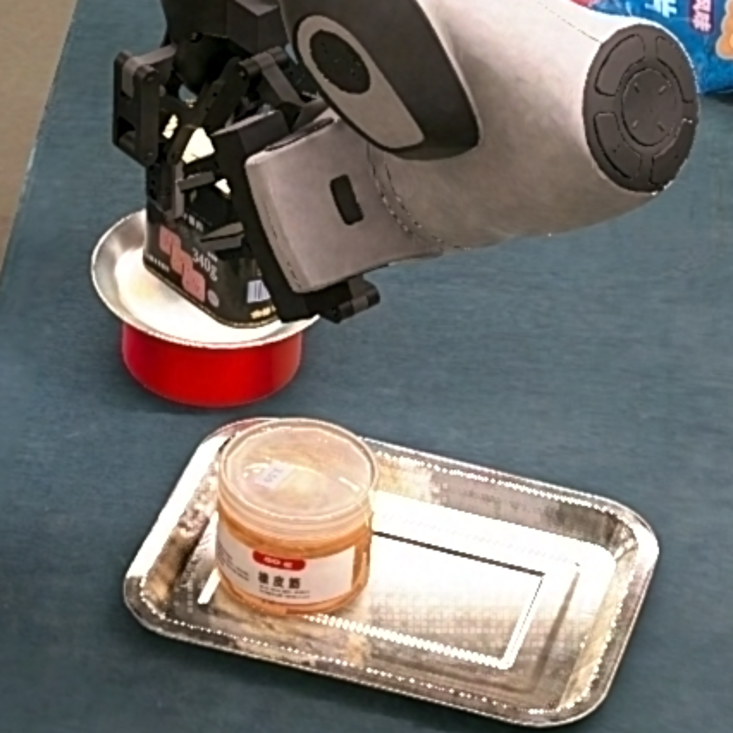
> Camera-to-rectangular metal tray located at (470, 615) range (feet)? Round it. Answer in JSON.
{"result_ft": 6}
> Would you say the point at (332, 279) or the point at (248, 384) is farther from the camera? Answer in JSON.
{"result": "point at (248, 384)"}
> Under 10 feet from the camera, the round metal tray located at (129, 284)? Answer in JSON.
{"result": true}
> How far does the jar located at (279, 563) lie from the point of view of this shot (feet)? Round it. Answer in JSON.
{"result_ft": 6}
> Estimate the distance between the camera and the point at (143, 277). Report lengths in feet. Round it. Answer in JSON.
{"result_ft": 7}
